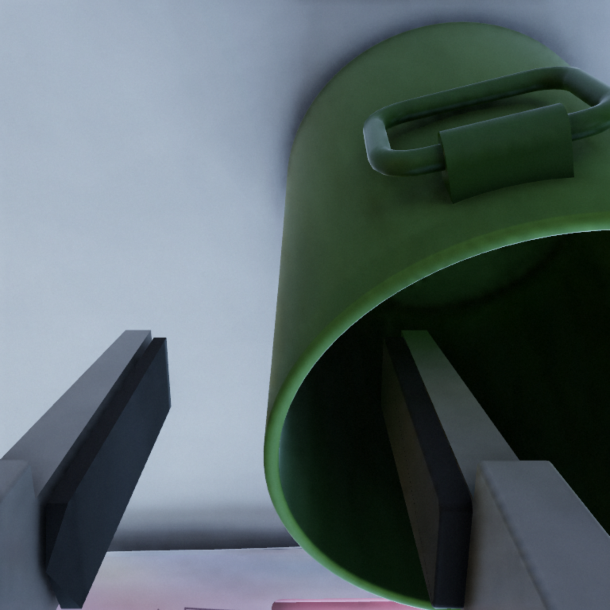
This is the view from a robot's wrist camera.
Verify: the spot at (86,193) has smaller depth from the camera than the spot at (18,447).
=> no
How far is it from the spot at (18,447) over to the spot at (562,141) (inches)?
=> Straight line: 2.6 inches.
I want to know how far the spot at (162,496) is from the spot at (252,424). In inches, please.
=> I get 2.0 inches.
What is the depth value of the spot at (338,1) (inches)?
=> Roughly 5.4 inches from the viewpoint.
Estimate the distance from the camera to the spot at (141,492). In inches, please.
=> About 9.1 inches from the camera.
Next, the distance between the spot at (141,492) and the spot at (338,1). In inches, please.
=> Around 6.9 inches.
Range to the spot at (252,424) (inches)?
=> Its depth is about 8.3 inches.
